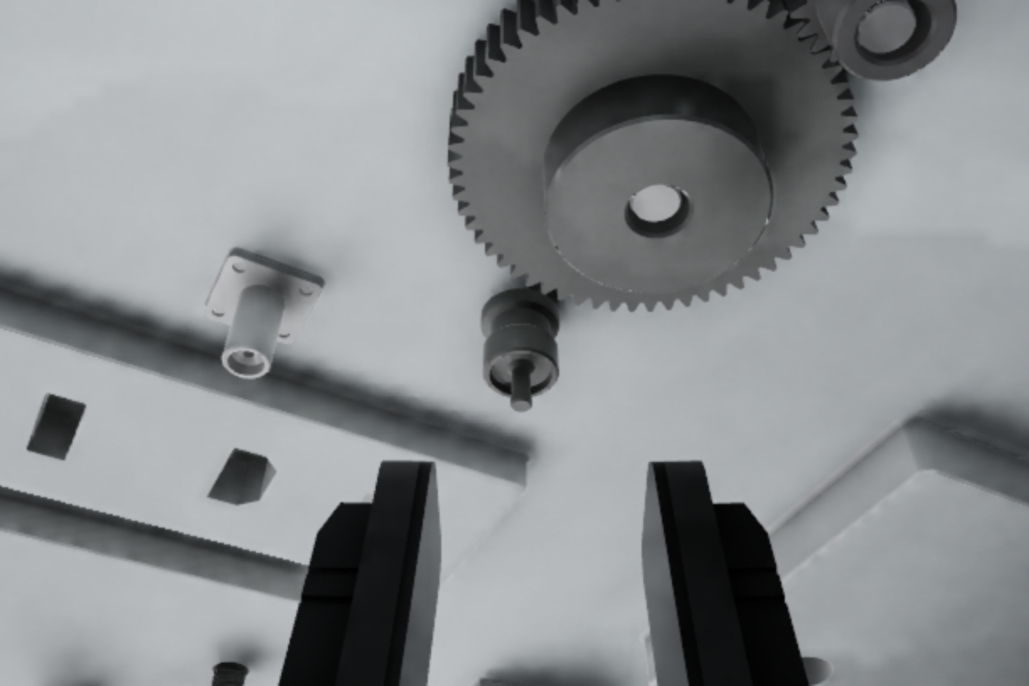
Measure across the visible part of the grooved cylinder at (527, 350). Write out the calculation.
Real span: about 1.3 cm
Endpoints: (483, 350), (557, 350)
Apparent span = 557 - 483 = 74 px
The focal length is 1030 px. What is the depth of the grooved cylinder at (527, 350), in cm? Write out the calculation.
Depth = focal length * real span / apparent span = 1030 * 1.3 / 74 = 18.1 cm
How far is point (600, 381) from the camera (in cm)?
20.6
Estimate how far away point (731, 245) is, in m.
0.155
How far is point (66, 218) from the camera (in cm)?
17.6
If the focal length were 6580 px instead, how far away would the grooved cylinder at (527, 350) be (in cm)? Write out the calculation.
Depth = focal length * real span / apparent span = 6580 * 1.3 / 74 = 115.6 cm
